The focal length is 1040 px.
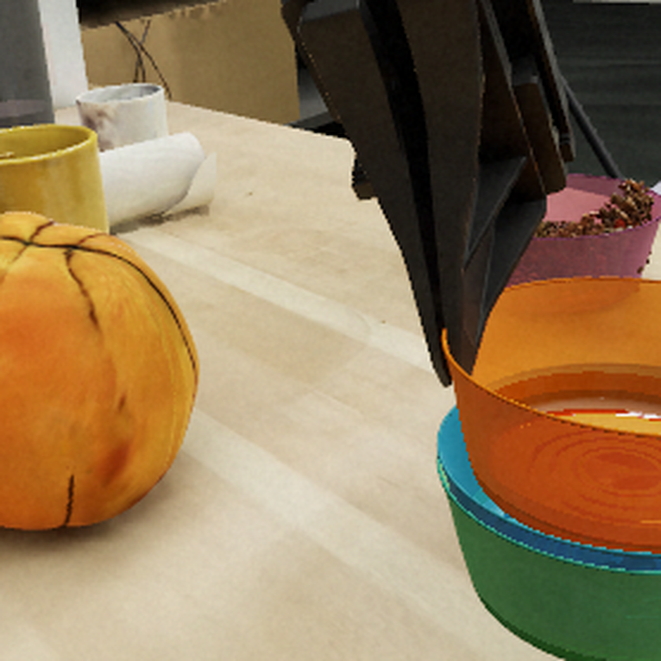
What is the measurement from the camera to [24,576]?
14.87 inches

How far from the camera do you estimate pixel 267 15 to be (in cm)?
209.5

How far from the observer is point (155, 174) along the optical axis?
75.7 centimetres

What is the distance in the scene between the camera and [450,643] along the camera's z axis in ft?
1.105

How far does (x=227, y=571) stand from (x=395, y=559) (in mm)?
62

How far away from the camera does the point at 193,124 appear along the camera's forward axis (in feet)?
3.499

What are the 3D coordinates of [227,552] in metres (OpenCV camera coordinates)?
(-0.039, 0.083, 0.387)

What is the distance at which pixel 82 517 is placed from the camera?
390 mm

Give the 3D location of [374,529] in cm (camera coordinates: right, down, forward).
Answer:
(1.7, 7.6, 39.7)

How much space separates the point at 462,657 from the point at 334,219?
459 mm

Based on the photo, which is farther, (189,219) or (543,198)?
(189,219)

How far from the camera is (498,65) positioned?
32.8 centimetres

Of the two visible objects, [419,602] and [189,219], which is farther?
[189,219]

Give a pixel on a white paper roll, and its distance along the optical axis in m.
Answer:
(153, 184), 0.756 m

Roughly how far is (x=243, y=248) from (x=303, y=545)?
0.347 m

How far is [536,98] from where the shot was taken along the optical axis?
0.344m

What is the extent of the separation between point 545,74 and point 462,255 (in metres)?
0.076
